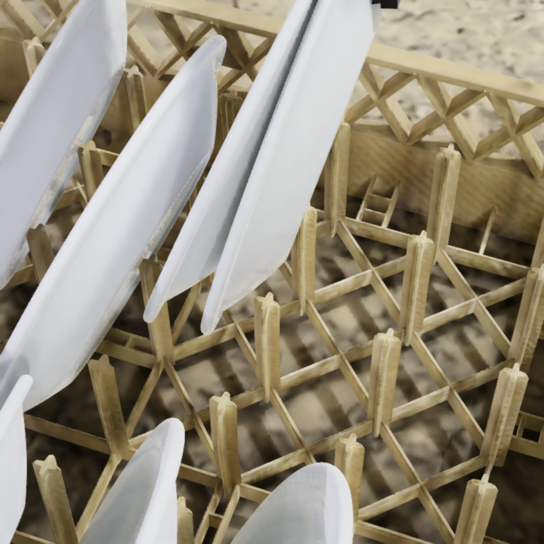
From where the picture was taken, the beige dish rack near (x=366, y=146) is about 681mm away.
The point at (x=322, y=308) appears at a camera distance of 668mm.
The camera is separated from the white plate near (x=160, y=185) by 479mm.
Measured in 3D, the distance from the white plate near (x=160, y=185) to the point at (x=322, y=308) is 209mm.
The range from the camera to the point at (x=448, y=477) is 588mm.
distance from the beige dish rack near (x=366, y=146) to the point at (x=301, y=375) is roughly 140mm
